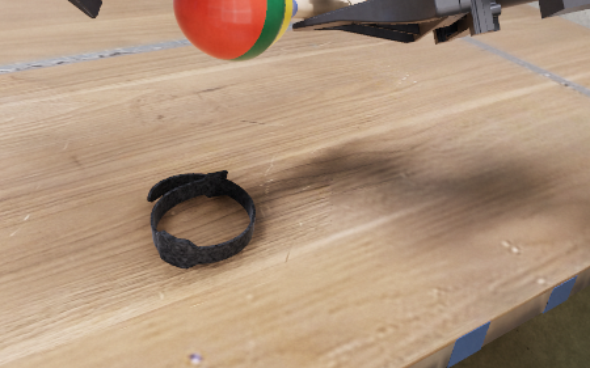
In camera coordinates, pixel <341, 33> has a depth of 31.3 in.
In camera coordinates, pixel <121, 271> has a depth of 15.4 in.
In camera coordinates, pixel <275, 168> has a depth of 20.1 in.
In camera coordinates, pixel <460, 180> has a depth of 20.7 in.
